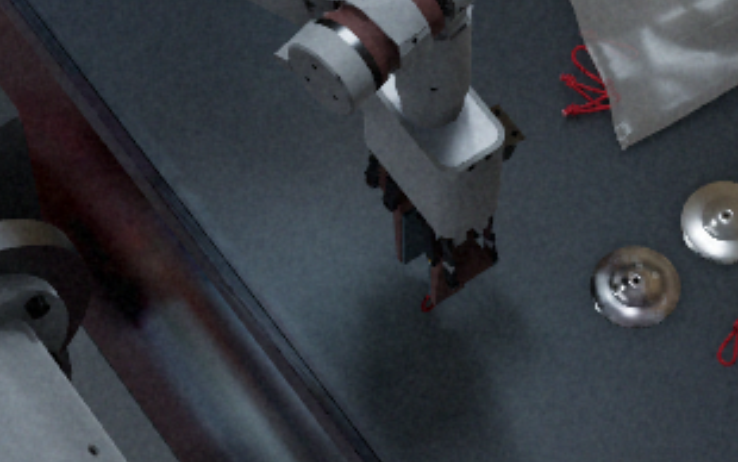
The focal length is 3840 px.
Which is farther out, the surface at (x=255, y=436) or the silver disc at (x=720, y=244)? The surface at (x=255, y=436)
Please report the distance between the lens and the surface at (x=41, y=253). 5.4 feet
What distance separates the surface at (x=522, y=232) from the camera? 7.5 feet
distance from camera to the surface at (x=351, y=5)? 6.3 feet
